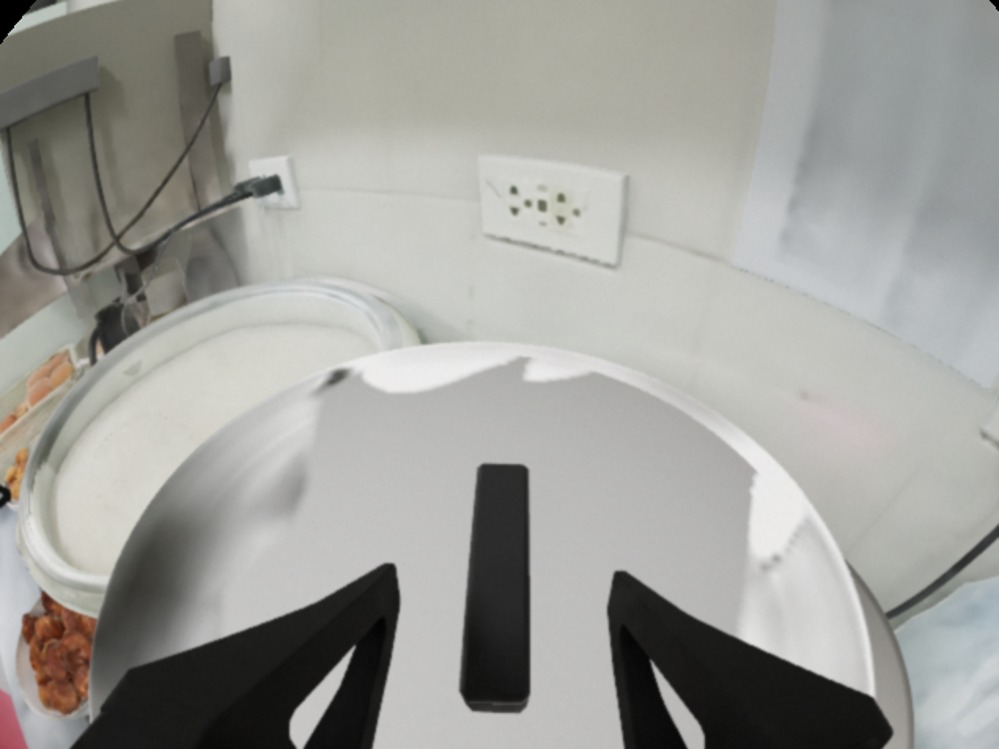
Q: How far ahead, along the approach direction, is the spot at [427, 154] from the gripper fingers (mm)?
A: 301
Q: Relative to the gripper, where exactly is the spot at [612, 170]: left/right, above/below, ahead/behind (mm)? Use signs: + is right and up and forward.
A: 68, 153, 216
Q: How much farther forward along the tool axis is the spot at [735, 255] than the fingertips (mm)?
A: 187
Q: lateral offset of the spot at [735, 255] from the gripper fingers (mm)? Count right as positive.
A: 147
Q: Test item: indicate whether the spot at [427, 154] is located left or right of the gripper.
A: left
Q: In the wrist-mounted camera's frame, is an up or a down shift needed to point at the spot at [735, 255]?
A: up
